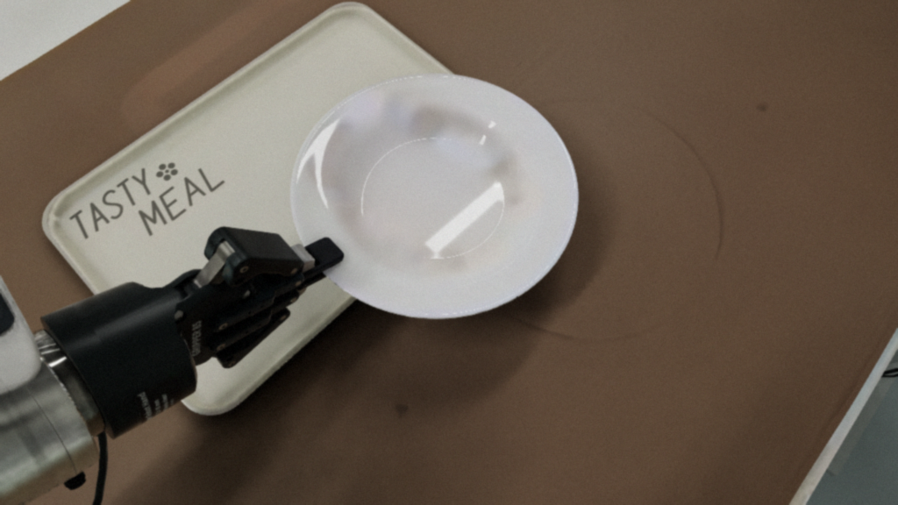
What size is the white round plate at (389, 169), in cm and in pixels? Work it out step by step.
Real span ≈ 22.4 cm
Opposite edges: (290, 195), (577, 195)
Span in pixels = 577 - 290 = 287 px
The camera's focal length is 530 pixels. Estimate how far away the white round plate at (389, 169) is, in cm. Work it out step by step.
Distance = focal length * real span / span in pixels = 530 * 22.4 / 287 = 41.4 cm
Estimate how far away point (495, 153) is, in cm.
45.7
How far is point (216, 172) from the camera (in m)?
0.506
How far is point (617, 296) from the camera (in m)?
0.458
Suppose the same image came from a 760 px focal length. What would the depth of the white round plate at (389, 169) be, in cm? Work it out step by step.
Distance = focal length * real span / span in pixels = 760 * 22.4 / 287 = 59.3 cm
